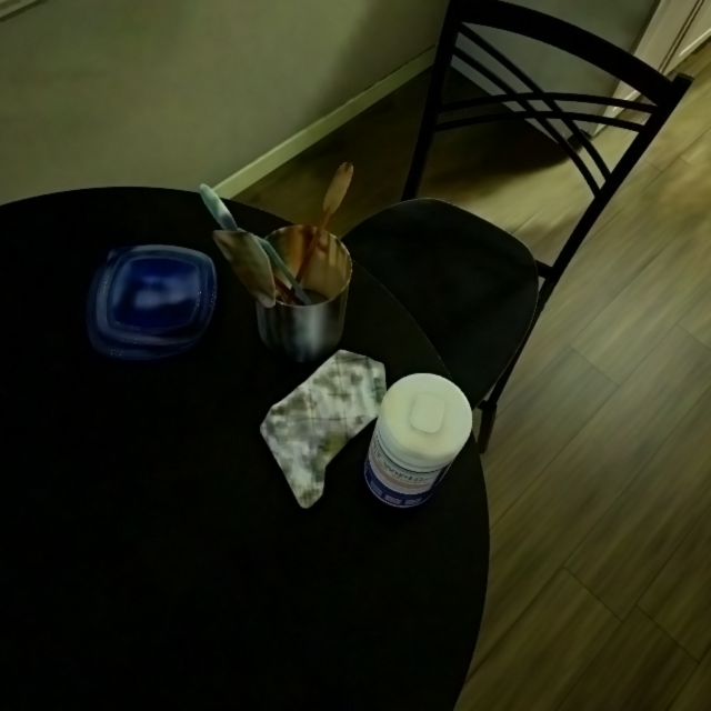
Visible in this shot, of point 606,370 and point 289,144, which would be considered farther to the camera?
point 289,144

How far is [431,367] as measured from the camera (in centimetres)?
104.3

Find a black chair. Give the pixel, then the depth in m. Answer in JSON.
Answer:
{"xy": [442, 243], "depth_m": 1.492}

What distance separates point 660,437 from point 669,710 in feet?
2.204

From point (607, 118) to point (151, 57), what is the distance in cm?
98.4

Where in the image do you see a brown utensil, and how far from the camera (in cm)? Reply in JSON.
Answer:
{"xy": [258, 269], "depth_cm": 81.7}

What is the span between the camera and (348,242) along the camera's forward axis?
148.9 centimetres

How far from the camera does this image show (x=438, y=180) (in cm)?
222.1

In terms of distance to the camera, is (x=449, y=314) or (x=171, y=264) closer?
(x=171, y=264)

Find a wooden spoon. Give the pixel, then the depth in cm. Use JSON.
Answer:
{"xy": [344, 179], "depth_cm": 93.4}

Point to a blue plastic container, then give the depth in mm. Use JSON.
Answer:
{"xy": [126, 297], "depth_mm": 1024}

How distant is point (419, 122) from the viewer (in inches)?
91.86

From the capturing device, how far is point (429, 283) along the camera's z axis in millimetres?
1446

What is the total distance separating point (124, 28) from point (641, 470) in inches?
64.19

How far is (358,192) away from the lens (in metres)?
2.169

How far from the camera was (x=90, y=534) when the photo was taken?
88.8cm

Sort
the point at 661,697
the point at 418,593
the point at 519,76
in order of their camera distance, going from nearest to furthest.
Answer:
the point at 418,593
the point at 519,76
the point at 661,697

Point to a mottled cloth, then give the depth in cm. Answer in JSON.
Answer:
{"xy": [360, 386], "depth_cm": 98.7}

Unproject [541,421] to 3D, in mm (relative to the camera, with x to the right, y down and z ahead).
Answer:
(505, 179, 1856)

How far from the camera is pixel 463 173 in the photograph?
88.32 inches

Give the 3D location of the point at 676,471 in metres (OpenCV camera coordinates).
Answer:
(0.853, 0.309, 1.821)

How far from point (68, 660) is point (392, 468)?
0.451 m
